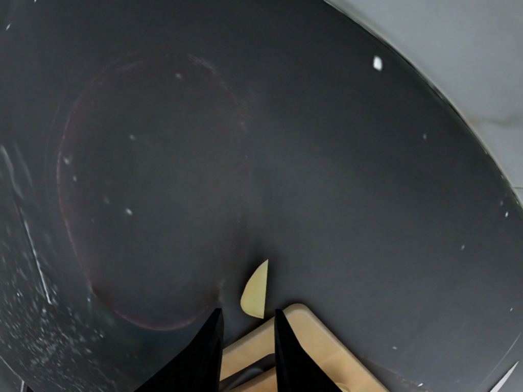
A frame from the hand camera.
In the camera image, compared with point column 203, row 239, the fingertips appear lower.
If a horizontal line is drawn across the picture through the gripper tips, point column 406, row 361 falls below it.
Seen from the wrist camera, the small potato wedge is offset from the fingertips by 0.4 cm to the right.
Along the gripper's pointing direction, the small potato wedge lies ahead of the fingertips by 4.3 cm.
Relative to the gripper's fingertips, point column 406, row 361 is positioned 14.5 cm to the right, 11.5 cm down and 1.6 cm forward.
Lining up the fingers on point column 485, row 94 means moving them 16.8 cm to the right and 12.0 cm up.
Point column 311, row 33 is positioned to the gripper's right.
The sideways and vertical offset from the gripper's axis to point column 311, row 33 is 4.5 cm to the right and 14.8 cm up.
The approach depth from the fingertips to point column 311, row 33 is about 12.1 cm.
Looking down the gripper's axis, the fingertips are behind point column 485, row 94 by 6.1 cm.
